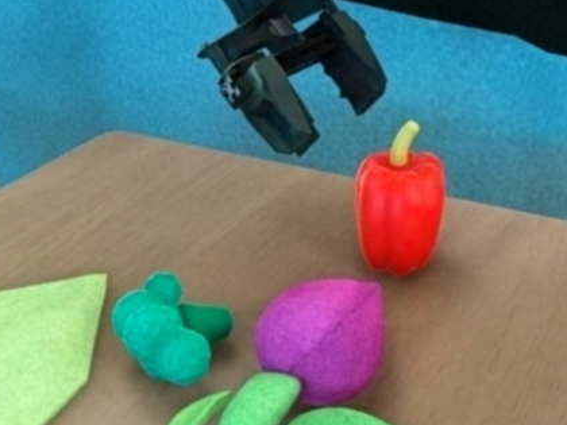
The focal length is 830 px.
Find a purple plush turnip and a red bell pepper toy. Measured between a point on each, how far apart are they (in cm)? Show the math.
Purple plush turnip: pixel (316, 364), depth ≈ 32.4 cm
Red bell pepper toy: pixel (411, 213), depth ≈ 40.4 cm
Offset across the image ≈ 7.6 cm
Depth offset = 40.4 − 32.4 = 8.0 cm
Distance = √(offset across the image² + depth offset²) = √(7.6² + 8.0²) = 11.0 cm
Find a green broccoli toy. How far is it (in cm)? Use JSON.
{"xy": [174, 350], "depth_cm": 34.5}
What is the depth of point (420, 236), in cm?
41.3
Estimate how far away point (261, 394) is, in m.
0.313
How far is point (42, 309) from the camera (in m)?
0.404
